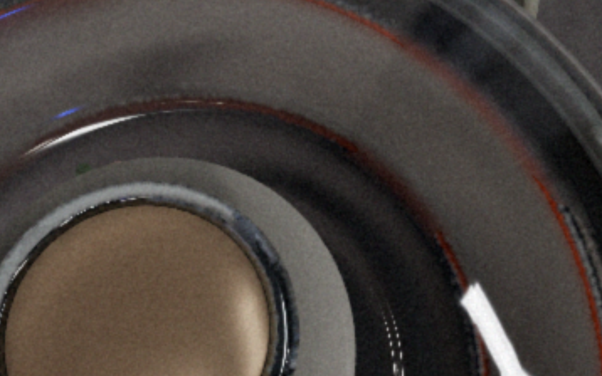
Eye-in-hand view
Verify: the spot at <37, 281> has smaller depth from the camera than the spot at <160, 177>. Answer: yes
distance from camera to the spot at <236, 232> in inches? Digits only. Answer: 4.5
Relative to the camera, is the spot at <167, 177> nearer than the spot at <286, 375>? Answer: no
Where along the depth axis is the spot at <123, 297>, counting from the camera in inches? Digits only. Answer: 4.2
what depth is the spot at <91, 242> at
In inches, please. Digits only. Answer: 4.4
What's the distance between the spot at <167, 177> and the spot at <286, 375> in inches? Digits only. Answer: 1.9
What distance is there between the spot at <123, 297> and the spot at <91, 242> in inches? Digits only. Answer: 0.4
